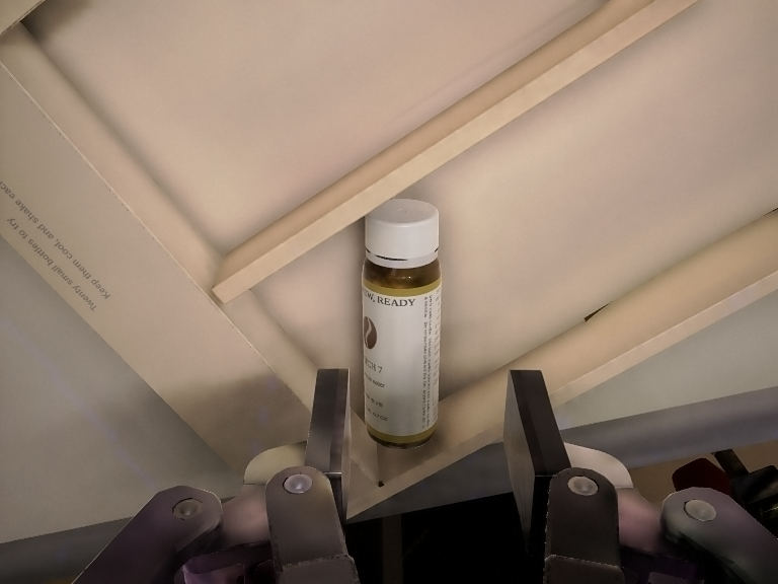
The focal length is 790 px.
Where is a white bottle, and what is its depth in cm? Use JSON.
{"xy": [402, 377], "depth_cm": 24.2}
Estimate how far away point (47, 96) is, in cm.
21.0
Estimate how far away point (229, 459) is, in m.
0.256
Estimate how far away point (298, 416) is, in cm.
24.8
